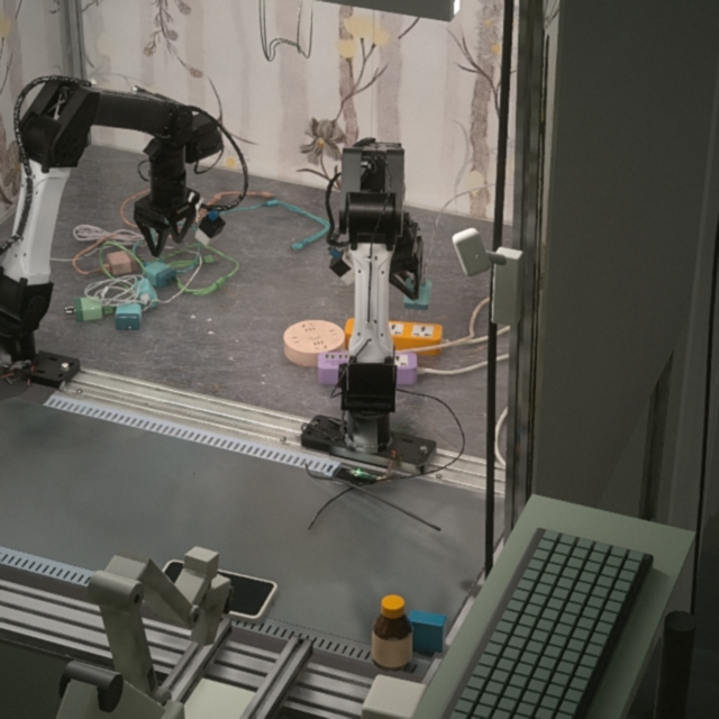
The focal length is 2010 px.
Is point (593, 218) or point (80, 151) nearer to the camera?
point (593, 218)

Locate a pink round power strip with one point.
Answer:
[308,346]

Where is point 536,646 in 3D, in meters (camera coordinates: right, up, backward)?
(0.188, -0.306, -2.137)

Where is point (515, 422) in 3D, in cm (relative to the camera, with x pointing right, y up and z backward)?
(20.4, -8.3, -262.6)

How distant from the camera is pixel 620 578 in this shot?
87.92 inches

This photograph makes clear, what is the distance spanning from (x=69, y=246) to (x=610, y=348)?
111.1 centimetres

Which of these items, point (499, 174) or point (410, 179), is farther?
point (410, 179)

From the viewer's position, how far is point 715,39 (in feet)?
10.621

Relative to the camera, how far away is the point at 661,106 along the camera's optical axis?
293.0cm

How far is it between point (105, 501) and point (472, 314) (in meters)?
0.779

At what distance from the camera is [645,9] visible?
269.1cm

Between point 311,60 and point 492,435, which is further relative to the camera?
point 311,60

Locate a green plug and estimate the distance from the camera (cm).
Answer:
[85, 305], 337.3 cm

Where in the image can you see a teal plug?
(419,303)

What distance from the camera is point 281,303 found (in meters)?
3.428

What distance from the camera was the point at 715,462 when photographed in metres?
2.886

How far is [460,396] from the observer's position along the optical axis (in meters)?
3.196

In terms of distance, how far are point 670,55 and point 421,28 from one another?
2.530ft

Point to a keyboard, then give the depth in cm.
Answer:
[567, 606], 219.3 cm

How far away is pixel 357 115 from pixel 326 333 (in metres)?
0.598

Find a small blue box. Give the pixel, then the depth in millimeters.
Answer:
[427,633], 2658 millimeters

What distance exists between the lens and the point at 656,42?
9.201 feet
